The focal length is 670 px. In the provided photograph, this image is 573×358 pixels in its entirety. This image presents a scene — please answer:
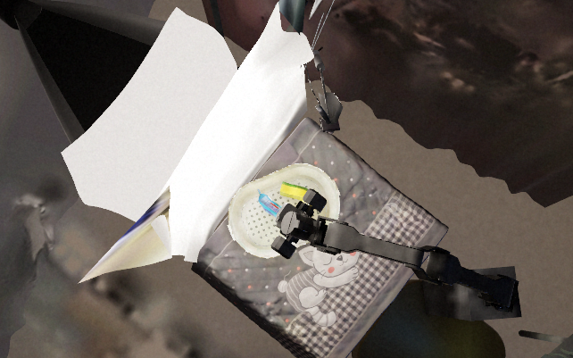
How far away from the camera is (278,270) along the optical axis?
186.1 cm

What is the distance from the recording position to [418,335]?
2400 mm

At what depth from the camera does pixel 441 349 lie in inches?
94.27

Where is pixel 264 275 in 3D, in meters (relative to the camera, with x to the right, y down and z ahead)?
(-0.061, 0.268, 1.856)

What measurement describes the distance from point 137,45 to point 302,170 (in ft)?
1.850

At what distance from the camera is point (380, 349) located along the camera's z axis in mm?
2390

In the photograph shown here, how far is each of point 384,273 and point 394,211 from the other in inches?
7.02

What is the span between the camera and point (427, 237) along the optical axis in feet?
6.170

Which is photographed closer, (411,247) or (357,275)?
(411,247)

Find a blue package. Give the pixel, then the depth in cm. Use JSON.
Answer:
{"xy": [269, 205], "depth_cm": 178.0}

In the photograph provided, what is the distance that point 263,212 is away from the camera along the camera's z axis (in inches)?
73.96

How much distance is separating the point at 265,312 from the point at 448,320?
2.849 feet

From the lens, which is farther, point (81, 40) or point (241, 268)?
point (241, 268)

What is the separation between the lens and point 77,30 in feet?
5.336

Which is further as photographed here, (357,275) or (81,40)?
(357,275)

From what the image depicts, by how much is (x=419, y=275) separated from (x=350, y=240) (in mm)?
181

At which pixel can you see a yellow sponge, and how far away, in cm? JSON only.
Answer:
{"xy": [298, 190], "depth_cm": 181.4}

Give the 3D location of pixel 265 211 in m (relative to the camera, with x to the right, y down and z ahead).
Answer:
(-0.057, 0.088, 1.820)

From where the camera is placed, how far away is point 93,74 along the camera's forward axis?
1.658 metres
